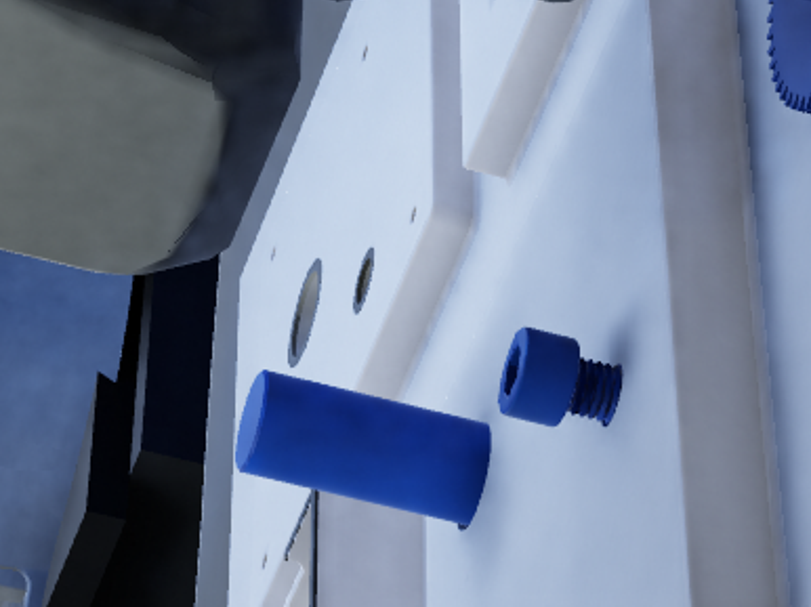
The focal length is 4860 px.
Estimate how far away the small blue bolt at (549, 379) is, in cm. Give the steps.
Actual size ≈ 1.7 cm
Opposite edges: (504, 368), (619, 397)
Size in pixels = √((619 - 504)² + (397 - 368)²) = 119 px
Distance = focal length × actual size / size in pixels = 4860 × 1.7 / 119 = 69.4 cm
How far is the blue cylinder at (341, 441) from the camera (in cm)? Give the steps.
Actual size ≈ 3.9 cm
Opposite edges: (241, 418), (487, 477)
Size in pixels = √((487 - 241)² + (477 - 418)²) = 253 px
Distance = focal length × actual size / size in pixels = 4860 × 3.9 / 253 = 74.9 cm
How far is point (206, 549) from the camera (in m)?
1.079
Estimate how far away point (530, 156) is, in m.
0.832
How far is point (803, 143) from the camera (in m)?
0.674
